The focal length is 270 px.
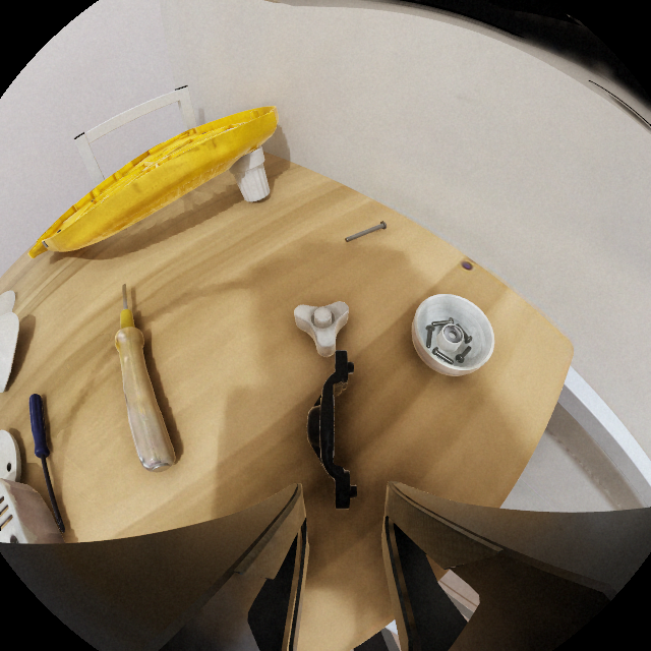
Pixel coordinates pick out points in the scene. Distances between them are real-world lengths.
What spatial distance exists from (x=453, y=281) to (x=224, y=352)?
126 mm

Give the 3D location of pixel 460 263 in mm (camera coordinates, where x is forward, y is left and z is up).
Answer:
(150, -82, 37)

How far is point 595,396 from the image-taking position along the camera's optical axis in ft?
0.350

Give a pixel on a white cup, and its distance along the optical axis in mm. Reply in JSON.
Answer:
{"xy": [447, 339], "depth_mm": 112}

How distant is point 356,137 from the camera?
0.574 feet

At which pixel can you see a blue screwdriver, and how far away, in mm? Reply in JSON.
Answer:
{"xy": [39, 440], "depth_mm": 79}

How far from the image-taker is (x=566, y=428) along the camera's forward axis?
0.538 feet

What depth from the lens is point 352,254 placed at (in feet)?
0.502

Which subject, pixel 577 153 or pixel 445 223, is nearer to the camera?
pixel 577 153

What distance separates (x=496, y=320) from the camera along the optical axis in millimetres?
127

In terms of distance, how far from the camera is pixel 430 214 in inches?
6.85

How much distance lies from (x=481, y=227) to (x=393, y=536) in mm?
172

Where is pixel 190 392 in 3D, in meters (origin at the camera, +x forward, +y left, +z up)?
(0.109, 0.060, -0.030)

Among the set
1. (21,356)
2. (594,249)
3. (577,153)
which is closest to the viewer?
(577,153)

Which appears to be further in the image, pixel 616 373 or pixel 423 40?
pixel 616 373

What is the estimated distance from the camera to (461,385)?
10.9 centimetres

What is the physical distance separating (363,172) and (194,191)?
5.88 inches

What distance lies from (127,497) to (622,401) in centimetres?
30.1

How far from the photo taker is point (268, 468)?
3.63 inches
